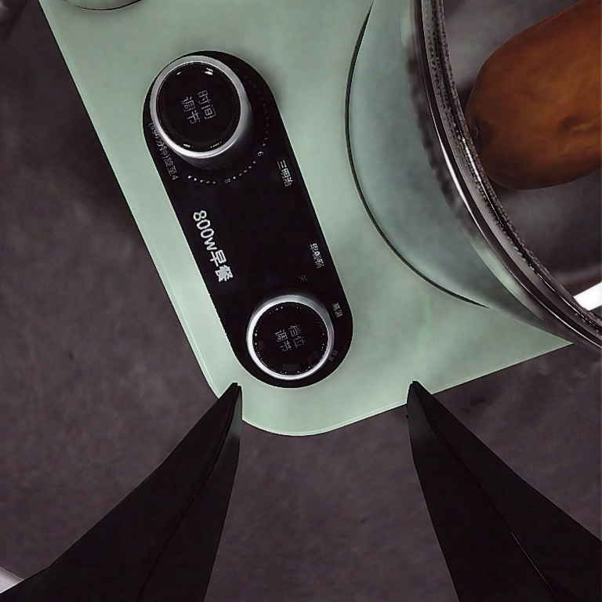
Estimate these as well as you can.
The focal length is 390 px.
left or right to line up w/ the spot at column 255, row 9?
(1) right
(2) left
(2) left
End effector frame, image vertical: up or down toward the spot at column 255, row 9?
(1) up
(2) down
(1) up
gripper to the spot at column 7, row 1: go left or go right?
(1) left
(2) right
(1) left
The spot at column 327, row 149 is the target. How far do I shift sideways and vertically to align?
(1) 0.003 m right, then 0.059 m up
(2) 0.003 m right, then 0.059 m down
(1) 0.003 m right, then 0.059 m up
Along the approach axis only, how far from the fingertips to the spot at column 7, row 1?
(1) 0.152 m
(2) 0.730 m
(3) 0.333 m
(1) 0.152 m
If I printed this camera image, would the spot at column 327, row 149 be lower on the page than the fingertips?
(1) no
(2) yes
(1) no
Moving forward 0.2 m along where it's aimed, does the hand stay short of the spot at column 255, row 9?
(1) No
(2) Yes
(1) No
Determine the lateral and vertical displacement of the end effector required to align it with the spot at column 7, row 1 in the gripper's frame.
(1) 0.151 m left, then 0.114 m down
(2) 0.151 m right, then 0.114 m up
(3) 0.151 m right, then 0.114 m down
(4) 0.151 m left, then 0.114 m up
(4) 0.151 m left, then 0.114 m up
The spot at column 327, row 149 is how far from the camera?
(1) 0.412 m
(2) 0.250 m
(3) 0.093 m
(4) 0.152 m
(4) 0.152 m
